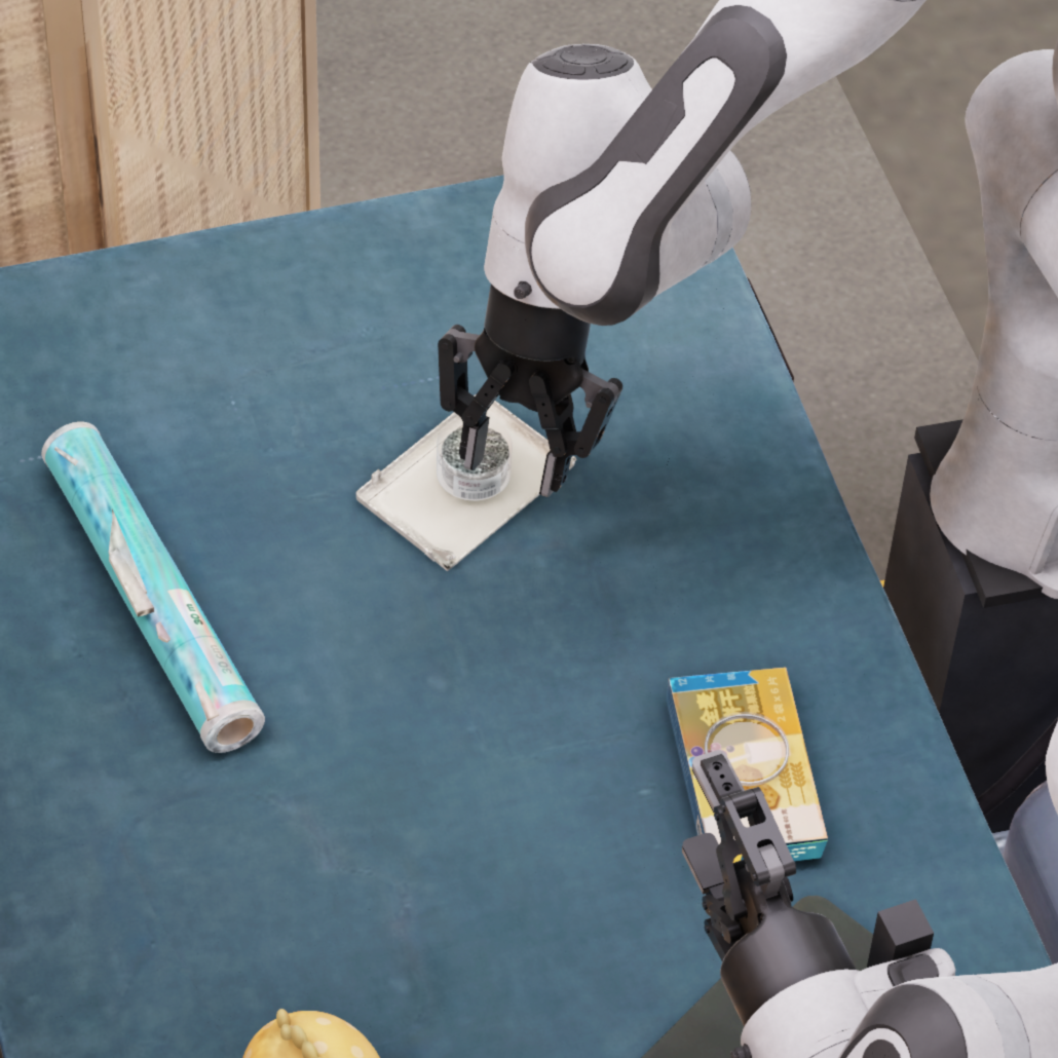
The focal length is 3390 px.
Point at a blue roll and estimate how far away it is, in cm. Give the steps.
Position in the image: (215, 716)
Edge pixels: (125, 602), (178, 571)
Span in pixels = sqrt((178 - 125)^2 + (602 - 571)^2) = 61 px
Real span ≈ 4.4 cm
Depth = focal length * real span / span in pixels = 3390 * 4.4 / 61 = 244.5 cm
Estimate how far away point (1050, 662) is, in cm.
266.0
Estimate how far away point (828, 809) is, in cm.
242.1
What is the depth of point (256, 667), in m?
2.470
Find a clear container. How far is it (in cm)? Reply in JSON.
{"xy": [458, 484], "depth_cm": 255.9}
